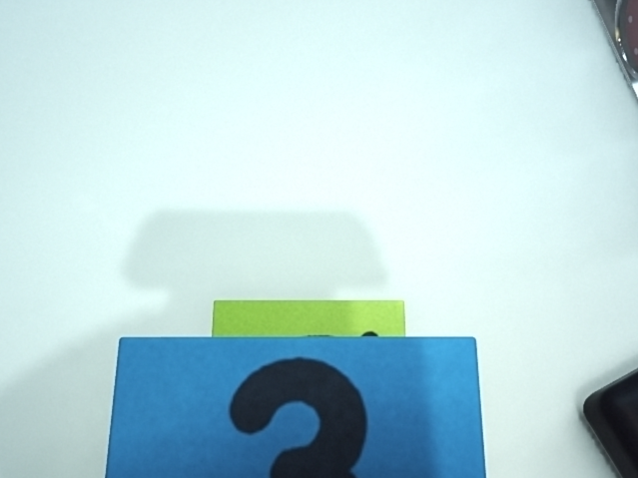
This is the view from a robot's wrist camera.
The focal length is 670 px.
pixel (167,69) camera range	0.259 m
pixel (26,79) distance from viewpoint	0.257 m
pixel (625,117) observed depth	0.252 m
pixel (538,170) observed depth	0.244 m
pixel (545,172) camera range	0.244 m
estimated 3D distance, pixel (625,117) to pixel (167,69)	0.176 m
